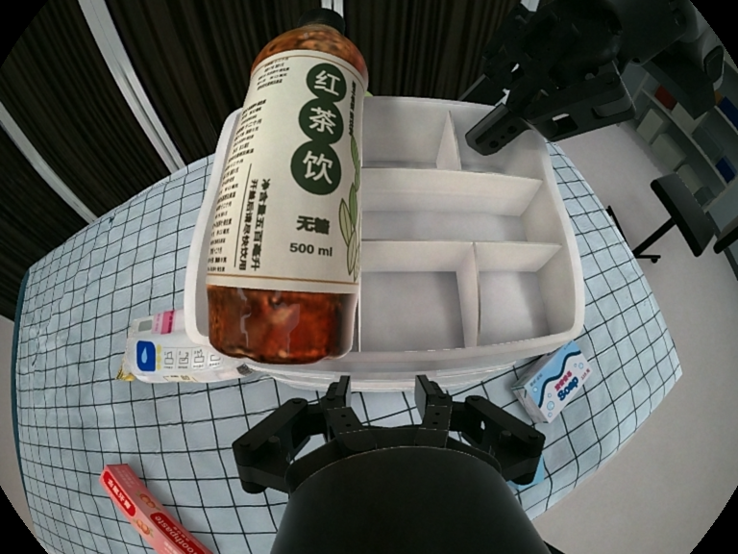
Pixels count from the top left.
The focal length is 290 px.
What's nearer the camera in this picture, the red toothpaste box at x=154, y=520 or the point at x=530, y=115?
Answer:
the point at x=530, y=115
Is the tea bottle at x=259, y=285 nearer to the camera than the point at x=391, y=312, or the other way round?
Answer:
the tea bottle at x=259, y=285
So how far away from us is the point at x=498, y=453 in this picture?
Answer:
103 mm
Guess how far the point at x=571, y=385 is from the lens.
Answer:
277 mm
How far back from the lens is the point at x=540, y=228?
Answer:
165 mm
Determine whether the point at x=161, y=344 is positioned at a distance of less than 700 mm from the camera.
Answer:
yes
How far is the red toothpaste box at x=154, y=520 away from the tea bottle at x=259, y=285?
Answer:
389 mm
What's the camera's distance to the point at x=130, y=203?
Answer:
450 mm
